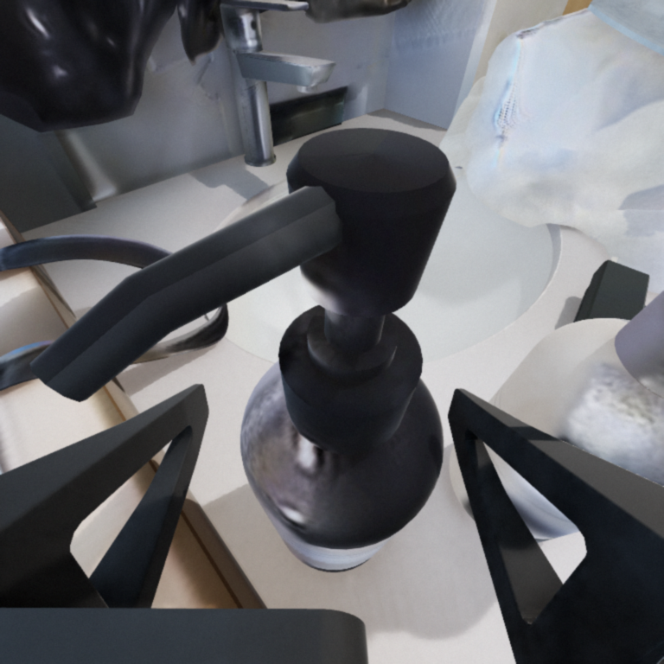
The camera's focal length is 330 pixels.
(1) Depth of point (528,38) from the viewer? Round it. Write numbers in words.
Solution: Thirty-two centimetres
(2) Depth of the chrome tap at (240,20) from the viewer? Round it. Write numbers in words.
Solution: Thirty-two centimetres
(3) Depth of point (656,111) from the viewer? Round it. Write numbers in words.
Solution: Thirty-two centimetres
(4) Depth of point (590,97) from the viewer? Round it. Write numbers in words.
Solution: Thirty-three centimetres
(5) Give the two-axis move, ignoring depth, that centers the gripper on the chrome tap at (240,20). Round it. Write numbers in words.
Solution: Left: nine centimetres and up: nineteen centimetres
